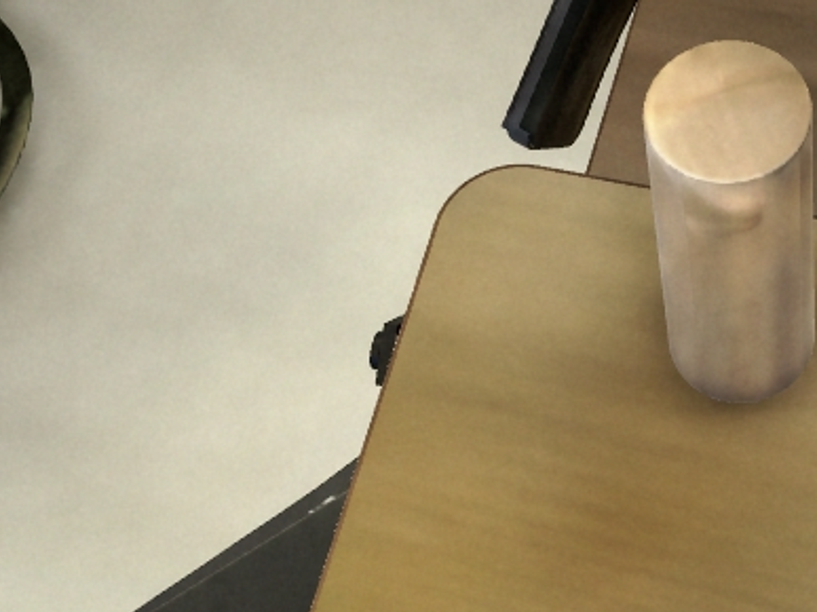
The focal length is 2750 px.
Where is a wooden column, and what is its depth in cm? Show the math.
Position in the image: (729, 180)
Endpoints: (654, 222), (812, 220)
Size in pixels = √((812 − 654)² + (222 − 220)²) = 158 px
Physical size ≈ 2.9 cm
Depth = focal length × physical size / size in pixels = 2750 × 2.9 / 158 = 50.5 cm
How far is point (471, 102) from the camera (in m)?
1.578
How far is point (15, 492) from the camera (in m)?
1.508
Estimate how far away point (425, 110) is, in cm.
158.0
